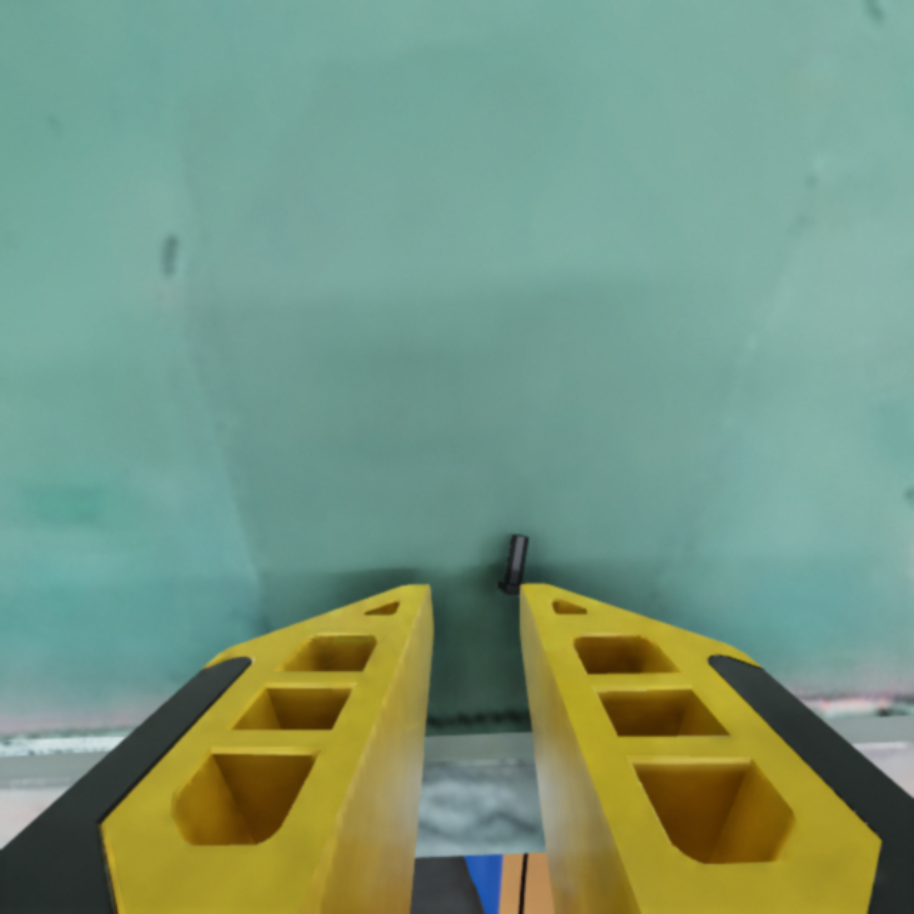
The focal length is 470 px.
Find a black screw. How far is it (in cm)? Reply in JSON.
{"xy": [514, 583], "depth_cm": 9.6}
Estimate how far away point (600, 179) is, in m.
0.094
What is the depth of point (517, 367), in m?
0.097
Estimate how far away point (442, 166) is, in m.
0.094
